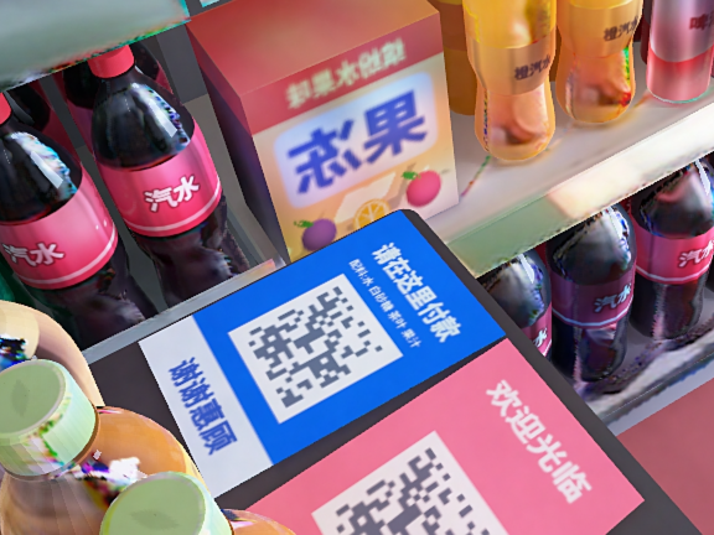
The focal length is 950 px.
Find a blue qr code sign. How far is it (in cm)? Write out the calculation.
Position in the image: (252, 387)
Endpoints: (176, 420), (456, 275)
Size in pixels = sqrt((456 - 176)^2 + (420 - 275)^2) = 315 px
Real size: about 18.2 cm
Distance = focal length * real size / size in pixels = 950 * 18.2 / 315 = 54.9 cm
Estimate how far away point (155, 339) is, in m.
0.574
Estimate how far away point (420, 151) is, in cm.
86.8
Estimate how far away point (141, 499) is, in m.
0.252
